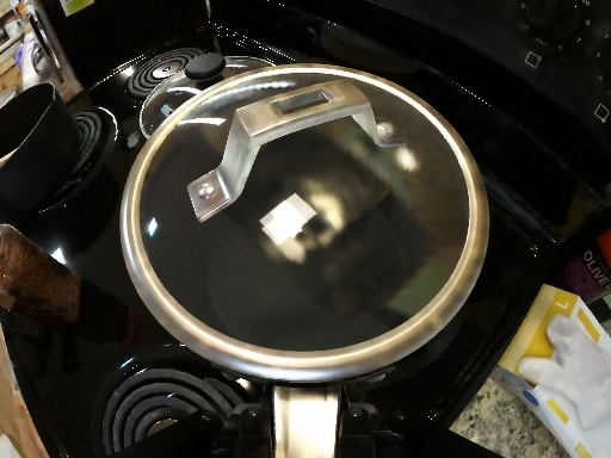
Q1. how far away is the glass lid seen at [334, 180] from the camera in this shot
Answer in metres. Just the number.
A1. 0.122

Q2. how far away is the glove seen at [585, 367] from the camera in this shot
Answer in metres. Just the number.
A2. 0.204

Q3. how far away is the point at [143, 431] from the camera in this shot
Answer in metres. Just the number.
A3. 0.200

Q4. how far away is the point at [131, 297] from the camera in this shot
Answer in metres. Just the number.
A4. 0.271

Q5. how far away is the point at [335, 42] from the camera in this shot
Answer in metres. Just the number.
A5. 0.373

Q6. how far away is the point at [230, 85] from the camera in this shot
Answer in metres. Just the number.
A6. 0.168

